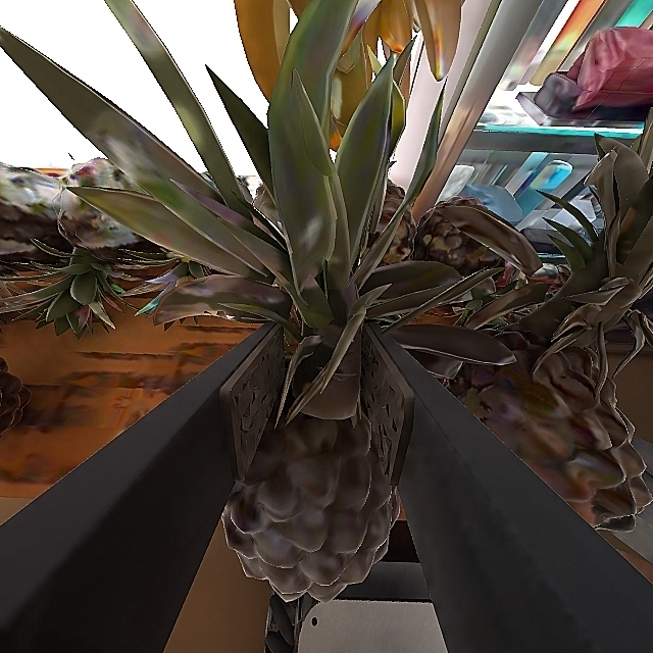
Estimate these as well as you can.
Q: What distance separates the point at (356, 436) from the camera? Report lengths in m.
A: 0.077 m
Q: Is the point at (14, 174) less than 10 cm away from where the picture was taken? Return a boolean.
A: False
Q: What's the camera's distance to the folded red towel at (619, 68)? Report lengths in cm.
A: 28.4 cm
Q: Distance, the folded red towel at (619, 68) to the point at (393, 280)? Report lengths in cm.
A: 58.0 cm
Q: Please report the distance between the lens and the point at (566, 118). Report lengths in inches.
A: 12.8 in
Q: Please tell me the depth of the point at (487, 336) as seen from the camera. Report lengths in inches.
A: 2.9 in
